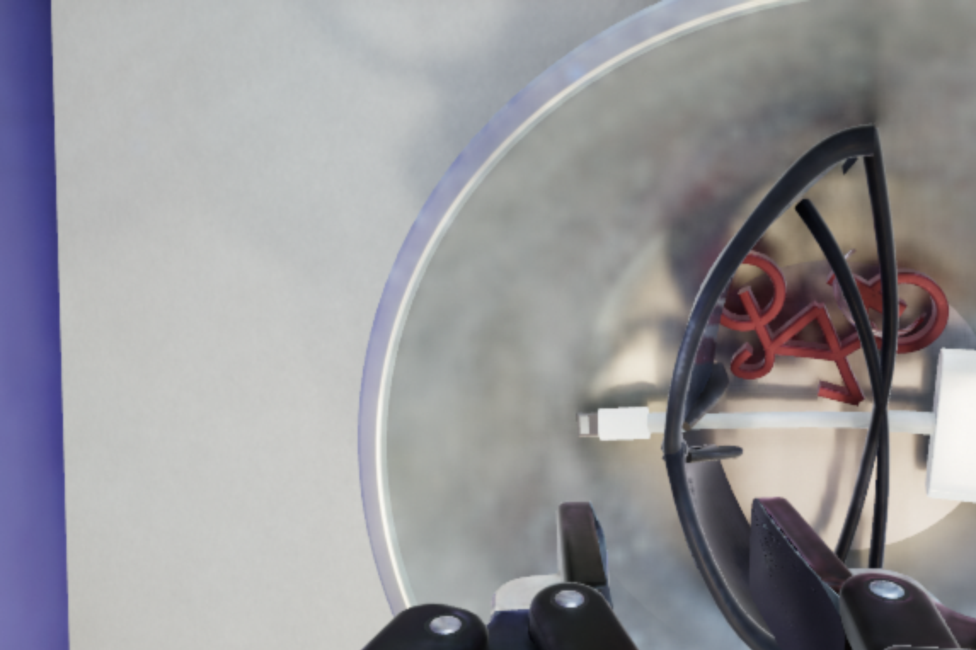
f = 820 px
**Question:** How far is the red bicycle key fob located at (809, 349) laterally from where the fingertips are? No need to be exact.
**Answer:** right 2 in

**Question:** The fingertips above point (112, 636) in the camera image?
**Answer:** yep

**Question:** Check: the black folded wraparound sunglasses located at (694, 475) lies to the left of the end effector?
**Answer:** nope

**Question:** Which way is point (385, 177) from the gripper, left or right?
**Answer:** left

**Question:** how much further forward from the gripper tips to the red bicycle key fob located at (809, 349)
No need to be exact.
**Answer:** approx. 2 in

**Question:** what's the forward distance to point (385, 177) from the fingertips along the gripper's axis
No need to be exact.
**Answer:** approx. 4 in

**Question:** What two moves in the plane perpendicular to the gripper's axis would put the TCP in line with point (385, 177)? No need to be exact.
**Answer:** left 3 in, up 3 in

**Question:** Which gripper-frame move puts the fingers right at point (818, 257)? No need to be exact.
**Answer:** right 2 in, up 2 in, forward 2 in

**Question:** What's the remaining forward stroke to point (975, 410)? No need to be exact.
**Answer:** approx. 1 in

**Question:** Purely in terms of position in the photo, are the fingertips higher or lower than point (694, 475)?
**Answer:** lower

